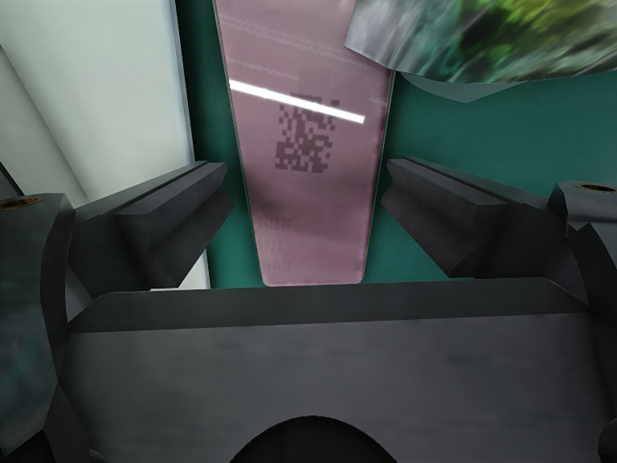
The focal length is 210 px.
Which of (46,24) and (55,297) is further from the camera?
(46,24)

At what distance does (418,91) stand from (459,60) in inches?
0.94

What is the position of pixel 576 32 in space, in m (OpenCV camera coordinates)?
(0.084, -0.062, 0.066)

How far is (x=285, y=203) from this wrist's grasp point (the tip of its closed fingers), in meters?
0.02

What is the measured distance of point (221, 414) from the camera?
0.01 m

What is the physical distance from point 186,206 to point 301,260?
0.08 m

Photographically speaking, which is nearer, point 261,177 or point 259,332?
point 259,332

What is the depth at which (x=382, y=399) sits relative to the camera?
14 mm

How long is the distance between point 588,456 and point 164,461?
0.02m

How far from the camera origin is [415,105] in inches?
3.90

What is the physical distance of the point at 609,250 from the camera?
0.070 ft

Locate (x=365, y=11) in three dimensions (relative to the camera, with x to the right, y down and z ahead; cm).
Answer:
(1.9, -7.4, 7.2)

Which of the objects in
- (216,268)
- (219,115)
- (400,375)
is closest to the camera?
(400,375)

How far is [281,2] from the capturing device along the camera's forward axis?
0.238ft

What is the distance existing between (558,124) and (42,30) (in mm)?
219

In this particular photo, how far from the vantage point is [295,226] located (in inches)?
4.61

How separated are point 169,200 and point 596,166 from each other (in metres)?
0.20

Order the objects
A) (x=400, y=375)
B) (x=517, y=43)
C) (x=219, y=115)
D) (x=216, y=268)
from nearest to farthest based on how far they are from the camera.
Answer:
(x=400, y=375), (x=517, y=43), (x=219, y=115), (x=216, y=268)

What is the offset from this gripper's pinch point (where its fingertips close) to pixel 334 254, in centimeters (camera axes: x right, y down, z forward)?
(1.6, 4.1, 1.8)

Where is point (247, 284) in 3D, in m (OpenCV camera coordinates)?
(-0.042, 0.037, 0.149)

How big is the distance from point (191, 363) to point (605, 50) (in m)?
0.13

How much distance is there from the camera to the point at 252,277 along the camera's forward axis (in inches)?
5.75

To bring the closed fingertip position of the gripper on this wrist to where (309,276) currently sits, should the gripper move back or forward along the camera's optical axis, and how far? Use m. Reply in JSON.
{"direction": "forward", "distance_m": 0.027}

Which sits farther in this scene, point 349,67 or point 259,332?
point 349,67

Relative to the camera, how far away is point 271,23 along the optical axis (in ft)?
0.25

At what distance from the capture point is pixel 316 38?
0.08 meters

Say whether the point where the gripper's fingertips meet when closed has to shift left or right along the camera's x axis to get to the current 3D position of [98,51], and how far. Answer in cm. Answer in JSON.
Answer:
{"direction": "left", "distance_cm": 7.6}
